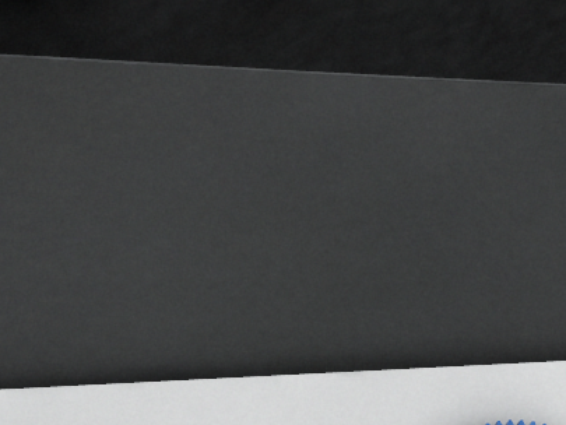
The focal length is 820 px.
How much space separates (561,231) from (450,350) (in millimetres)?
60

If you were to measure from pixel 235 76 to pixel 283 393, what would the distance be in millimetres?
131

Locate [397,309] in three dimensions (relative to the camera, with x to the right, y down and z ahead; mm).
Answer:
(38, 32, 266)

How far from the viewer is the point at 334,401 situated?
242 millimetres

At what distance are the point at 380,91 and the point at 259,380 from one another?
4.93 inches

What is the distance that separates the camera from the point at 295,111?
0.308 meters

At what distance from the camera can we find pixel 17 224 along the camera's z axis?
0.287 meters

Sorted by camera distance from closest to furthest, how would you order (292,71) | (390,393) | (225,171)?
1. (390,393)
2. (225,171)
3. (292,71)

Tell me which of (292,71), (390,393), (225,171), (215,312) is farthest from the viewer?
(292,71)

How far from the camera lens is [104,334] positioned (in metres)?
0.265

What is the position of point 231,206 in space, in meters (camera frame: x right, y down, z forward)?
(-0.018, -0.002, 0.288)

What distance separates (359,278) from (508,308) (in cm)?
5.0

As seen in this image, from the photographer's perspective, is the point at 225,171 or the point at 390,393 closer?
the point at 390,393

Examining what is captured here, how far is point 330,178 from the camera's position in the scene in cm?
29.3

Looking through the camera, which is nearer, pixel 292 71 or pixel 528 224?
pixel 528 224

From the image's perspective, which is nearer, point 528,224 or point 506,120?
point 528,224

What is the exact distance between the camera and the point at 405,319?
0.865 ft

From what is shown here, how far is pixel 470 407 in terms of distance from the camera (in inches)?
9.42

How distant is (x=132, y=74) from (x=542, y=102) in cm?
15.7

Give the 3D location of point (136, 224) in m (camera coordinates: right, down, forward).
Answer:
(-0.051, 0.004, 0.286)

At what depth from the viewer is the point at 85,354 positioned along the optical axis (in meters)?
0.262

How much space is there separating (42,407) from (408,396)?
0.110 meters

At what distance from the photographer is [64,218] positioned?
28.8 centimetres
